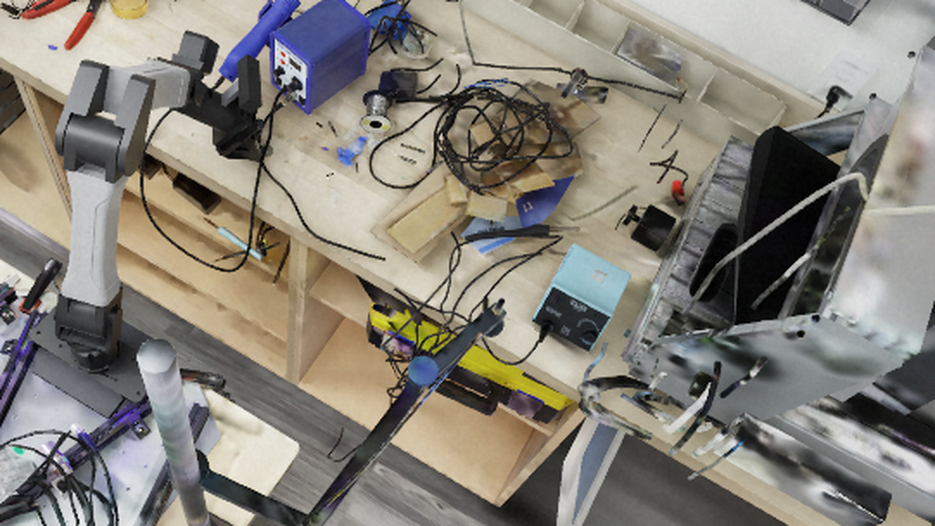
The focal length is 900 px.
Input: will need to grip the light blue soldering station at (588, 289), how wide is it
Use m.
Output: Somewhere near 0.11 meters.
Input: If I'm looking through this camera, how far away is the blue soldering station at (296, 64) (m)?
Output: About 1.53 meters from the camera.
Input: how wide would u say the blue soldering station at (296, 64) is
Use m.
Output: It measures about 0.21 meters.
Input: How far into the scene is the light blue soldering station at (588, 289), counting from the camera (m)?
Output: 1.47 meters.
